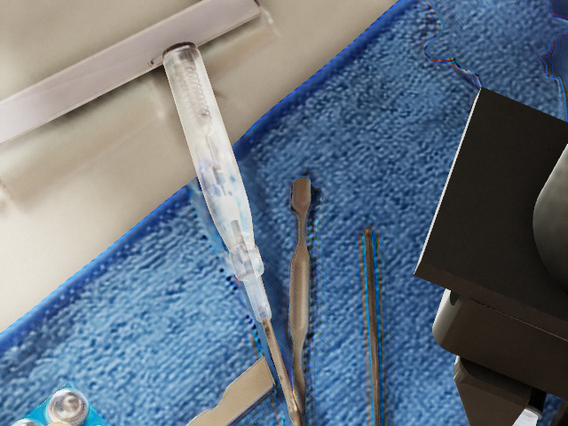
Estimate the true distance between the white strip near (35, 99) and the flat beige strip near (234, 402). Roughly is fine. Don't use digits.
Twelve centimetres

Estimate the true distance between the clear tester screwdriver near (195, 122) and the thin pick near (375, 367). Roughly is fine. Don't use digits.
Ten centimetres

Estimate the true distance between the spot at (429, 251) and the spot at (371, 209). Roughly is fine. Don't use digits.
Sixteen centimetres

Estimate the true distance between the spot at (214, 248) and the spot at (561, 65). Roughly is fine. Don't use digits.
Thirteen centimetres

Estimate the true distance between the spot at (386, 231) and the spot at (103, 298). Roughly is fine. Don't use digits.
Nine centimetres

